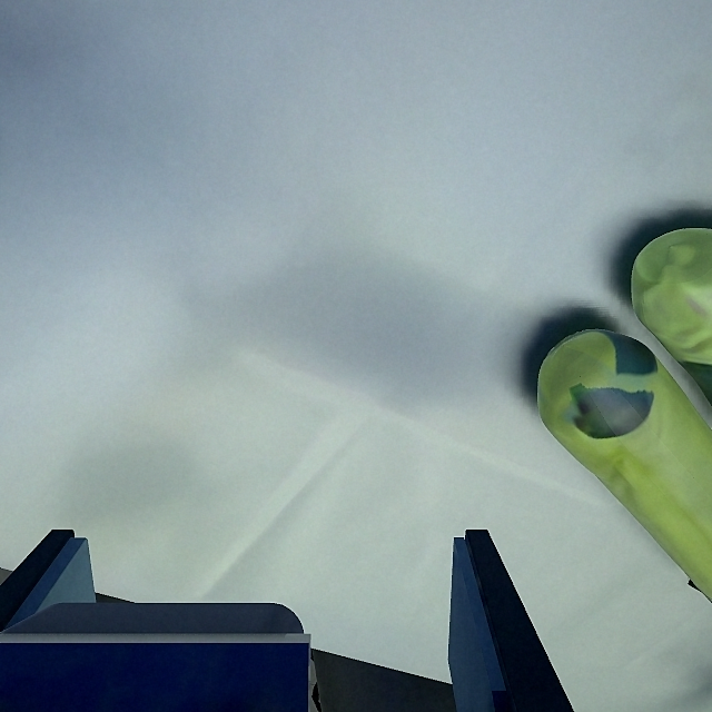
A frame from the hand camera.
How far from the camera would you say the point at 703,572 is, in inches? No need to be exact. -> Its depth is about 13 inches.
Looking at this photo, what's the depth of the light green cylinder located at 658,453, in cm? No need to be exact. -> That's 27 centimeters.
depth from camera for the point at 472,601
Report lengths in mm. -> Looks like 111 millimeters.
